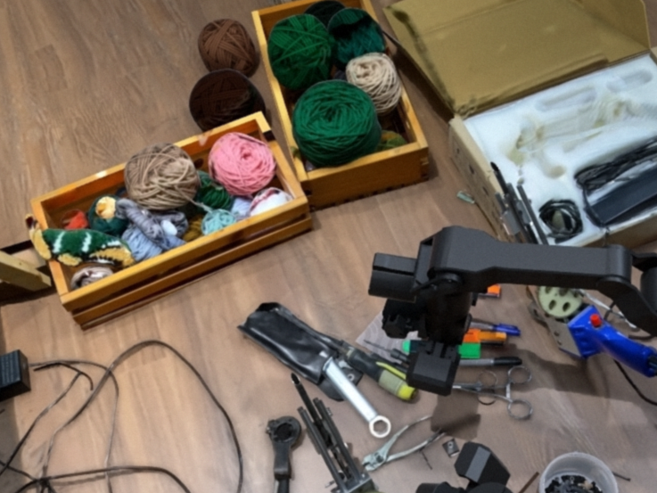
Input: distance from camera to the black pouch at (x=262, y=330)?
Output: Roughly 1.35 metres
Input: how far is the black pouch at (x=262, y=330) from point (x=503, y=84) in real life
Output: Roughly 0.60 metres
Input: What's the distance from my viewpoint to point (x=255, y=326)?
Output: Roughly 1.35 metres
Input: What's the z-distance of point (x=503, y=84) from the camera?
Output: Roughly 1.49 metres
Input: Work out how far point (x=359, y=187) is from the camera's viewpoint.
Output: Roughly 1.47 metres
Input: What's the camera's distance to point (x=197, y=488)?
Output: Roughly 1.25 metres
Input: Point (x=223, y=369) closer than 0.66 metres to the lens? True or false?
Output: False
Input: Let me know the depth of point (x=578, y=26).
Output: Roughly 1.58 metres
